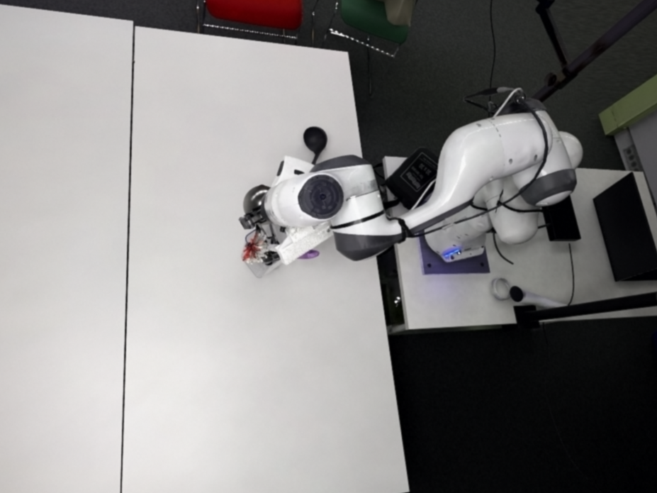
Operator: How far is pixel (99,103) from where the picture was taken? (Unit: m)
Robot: 1.35
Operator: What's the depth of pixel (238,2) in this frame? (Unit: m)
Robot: 1.96
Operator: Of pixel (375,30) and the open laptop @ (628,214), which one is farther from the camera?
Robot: pixel (375,30)
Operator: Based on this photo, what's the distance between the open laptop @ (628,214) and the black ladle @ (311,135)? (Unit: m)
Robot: 1.15
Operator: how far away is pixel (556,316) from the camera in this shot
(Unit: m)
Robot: 1.39
